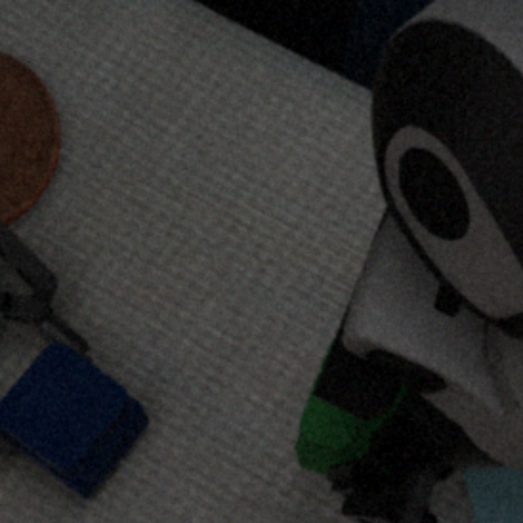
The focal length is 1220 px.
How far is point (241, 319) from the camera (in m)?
0.80
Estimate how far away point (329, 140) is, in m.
0.83
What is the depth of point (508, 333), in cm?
40.8
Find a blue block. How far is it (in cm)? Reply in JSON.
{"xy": [81, 418], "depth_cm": 70.8}
